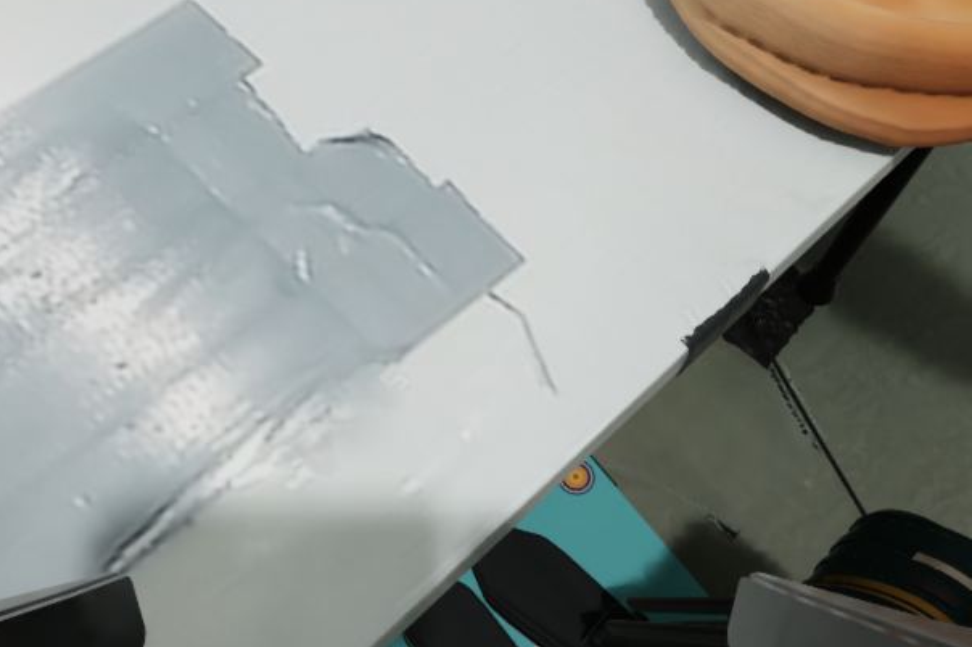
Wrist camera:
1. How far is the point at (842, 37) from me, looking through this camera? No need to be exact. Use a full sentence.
From the lens, the point at (842, 37) is about 37 centimeters away.
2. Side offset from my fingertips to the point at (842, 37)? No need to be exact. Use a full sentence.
Centering the tool tip on the point at (842, 37) calls for a sideways translation of 14 centimeters right.
